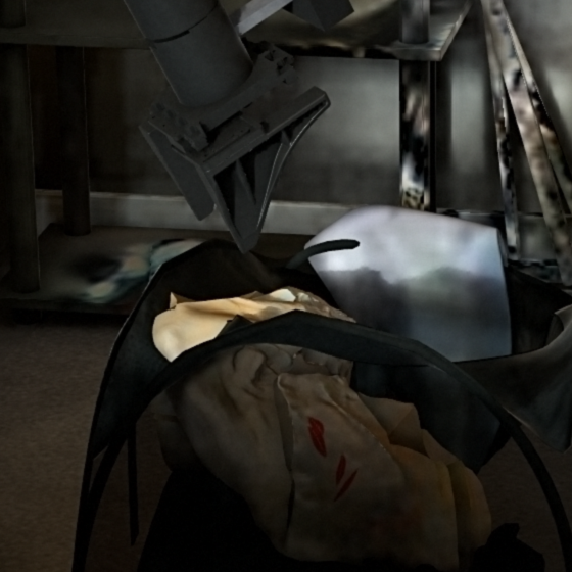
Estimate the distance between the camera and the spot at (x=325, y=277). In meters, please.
2.1m
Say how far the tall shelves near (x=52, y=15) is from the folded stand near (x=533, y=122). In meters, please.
0.6m
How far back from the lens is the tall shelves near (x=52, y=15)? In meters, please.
3.3m
